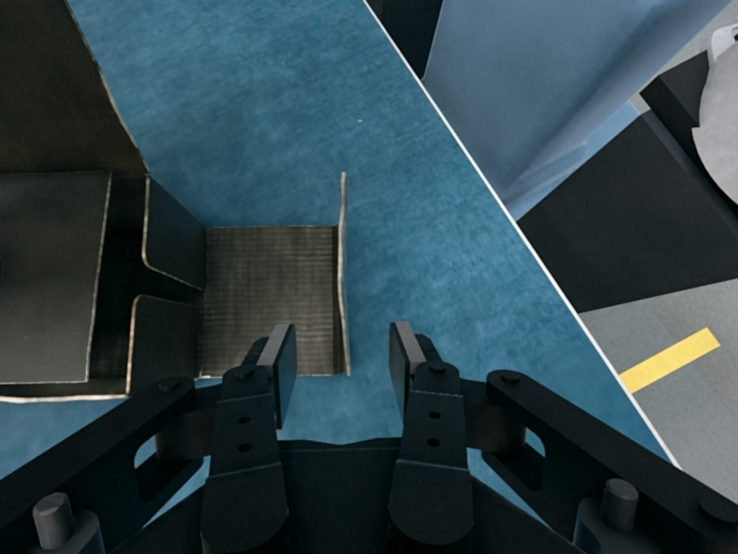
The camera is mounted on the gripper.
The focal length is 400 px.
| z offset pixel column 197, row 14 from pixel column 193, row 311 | 6.4 cm. |
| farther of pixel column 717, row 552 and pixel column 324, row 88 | Pixel column 324, row 88. |
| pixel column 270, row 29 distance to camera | 31.4 cm. |
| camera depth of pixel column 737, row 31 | 30.7 cm. |
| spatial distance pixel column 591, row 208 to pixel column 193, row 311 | 37.7 cm. |
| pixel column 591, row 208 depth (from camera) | 40.9 cm. |
